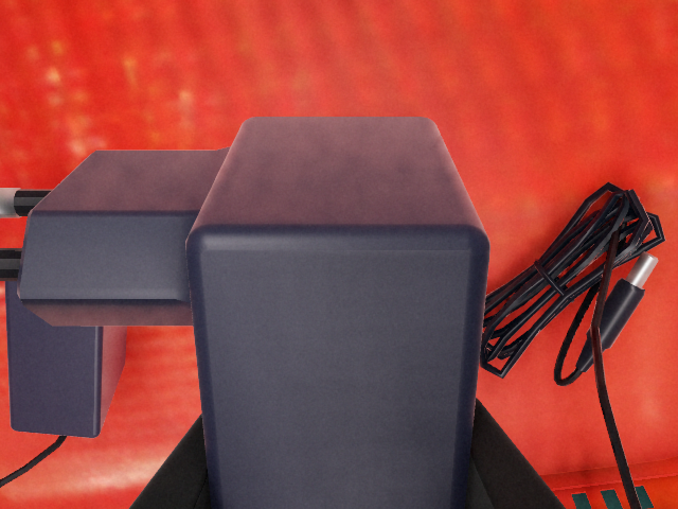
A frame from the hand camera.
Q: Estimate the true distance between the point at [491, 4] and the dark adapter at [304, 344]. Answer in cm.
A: 17.3
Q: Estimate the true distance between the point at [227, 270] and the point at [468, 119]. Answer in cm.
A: 17.6
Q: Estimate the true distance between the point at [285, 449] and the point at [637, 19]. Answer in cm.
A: 19.1
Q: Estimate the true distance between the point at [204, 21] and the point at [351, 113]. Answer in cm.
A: 5.2
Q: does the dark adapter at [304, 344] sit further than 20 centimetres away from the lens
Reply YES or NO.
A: NO
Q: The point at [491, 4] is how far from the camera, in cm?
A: 21.2
